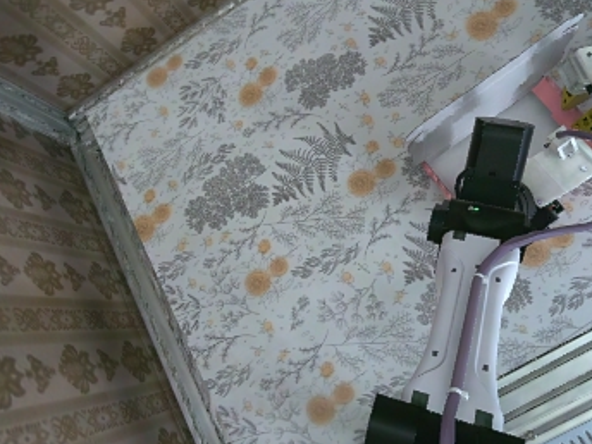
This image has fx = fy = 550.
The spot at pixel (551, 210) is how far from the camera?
24.3 inches
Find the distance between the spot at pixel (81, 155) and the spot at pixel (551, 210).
31.9 inches
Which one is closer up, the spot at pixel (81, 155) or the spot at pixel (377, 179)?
the spot at pixel (377, 179)
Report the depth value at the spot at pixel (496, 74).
24.2 inches
